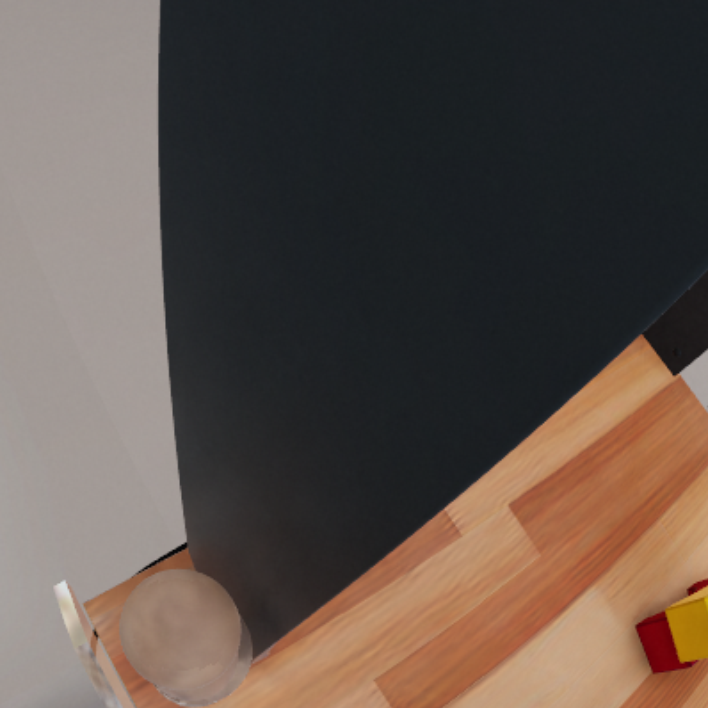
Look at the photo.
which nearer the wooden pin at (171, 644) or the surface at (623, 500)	wooden pin at (171, 644)
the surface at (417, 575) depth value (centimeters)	23.1
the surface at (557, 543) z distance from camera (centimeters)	25.8
